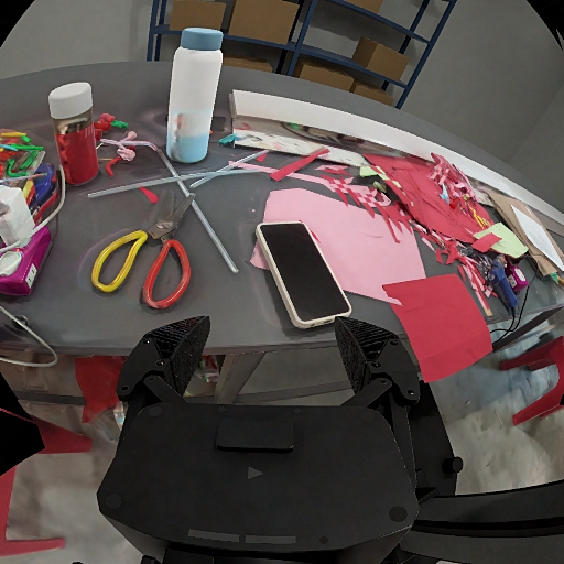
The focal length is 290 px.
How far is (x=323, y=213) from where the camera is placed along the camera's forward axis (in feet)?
1.60

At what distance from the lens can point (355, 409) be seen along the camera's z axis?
0.08 m

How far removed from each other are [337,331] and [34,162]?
494 millimetres

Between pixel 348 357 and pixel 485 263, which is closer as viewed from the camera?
pixel 348 357

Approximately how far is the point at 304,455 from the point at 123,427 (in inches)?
2.85

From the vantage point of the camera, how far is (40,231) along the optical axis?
0.28 m

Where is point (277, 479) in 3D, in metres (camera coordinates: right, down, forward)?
(-0.001, 0.049, 0.060)

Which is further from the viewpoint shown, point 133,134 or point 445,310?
point 133,134

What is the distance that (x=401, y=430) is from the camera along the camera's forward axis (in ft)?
0.31

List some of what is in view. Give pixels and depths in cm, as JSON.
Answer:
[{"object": "scissors", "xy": [172, 218], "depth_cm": 37.6}, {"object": "red paper sheet", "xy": [451, 328], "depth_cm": 41.7}, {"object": "pink paper sheet", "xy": [345, 242], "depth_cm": 45.8}, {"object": "red bottle", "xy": [71, 156], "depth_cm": 33.6}, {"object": "smartphone", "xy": [313, 300], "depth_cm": 35.0}, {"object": "red plastic stool", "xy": [551, 400], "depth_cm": 97.5}]

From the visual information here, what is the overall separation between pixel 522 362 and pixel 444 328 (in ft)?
4.74

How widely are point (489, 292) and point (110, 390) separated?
0.89m

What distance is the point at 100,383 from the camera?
57.6 cm

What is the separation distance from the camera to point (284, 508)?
0.05 m

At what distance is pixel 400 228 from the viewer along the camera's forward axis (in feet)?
1.75

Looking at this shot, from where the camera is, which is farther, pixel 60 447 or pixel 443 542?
pixel 60 447

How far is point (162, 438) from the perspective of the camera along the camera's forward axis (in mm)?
70

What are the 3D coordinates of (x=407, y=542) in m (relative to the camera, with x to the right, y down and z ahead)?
(0.274, 0.571, 0.415)
